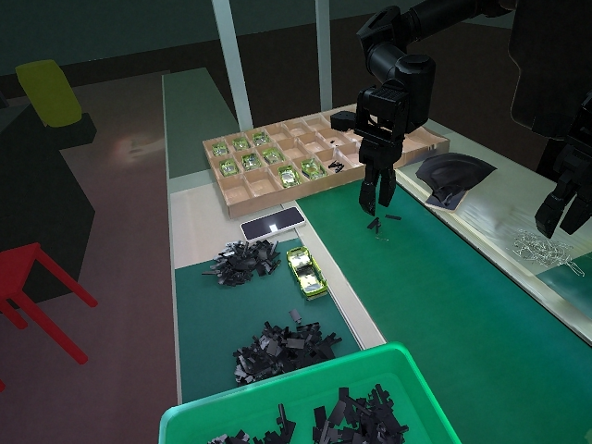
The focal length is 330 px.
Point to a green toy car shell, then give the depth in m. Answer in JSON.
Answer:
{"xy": [317, 289], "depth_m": 0.667}

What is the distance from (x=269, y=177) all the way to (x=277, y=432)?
699 mm

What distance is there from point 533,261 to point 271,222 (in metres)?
0.582

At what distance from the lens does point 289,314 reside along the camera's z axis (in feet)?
2.077

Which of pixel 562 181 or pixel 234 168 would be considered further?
pixel 234 168

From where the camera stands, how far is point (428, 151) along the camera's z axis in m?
1.016

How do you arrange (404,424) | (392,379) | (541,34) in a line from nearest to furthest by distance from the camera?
1. (404,424)
2. (392,379)
3. (541,34)

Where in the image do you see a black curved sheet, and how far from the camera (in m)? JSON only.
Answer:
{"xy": [450, 173], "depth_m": 0.866}

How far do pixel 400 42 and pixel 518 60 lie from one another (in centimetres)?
27.9

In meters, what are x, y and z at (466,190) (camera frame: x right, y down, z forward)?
(0.446, -0.083, 0.860)

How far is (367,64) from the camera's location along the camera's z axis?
0.799m

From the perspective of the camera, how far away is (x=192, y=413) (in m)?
0.456

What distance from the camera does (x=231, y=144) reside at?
125.6 centimetres

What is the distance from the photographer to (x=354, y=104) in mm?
1352

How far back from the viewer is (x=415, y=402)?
468 millimetres

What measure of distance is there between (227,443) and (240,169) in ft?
2.464

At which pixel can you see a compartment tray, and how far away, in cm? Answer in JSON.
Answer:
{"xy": [254, 185], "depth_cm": 101.5}

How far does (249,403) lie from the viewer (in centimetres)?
47.6

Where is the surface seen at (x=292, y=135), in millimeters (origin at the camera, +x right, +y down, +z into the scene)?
(-12, -316, 1203)

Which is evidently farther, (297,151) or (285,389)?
(297,151)

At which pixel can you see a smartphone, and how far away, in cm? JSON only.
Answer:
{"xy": [255, 232], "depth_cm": 82.7}
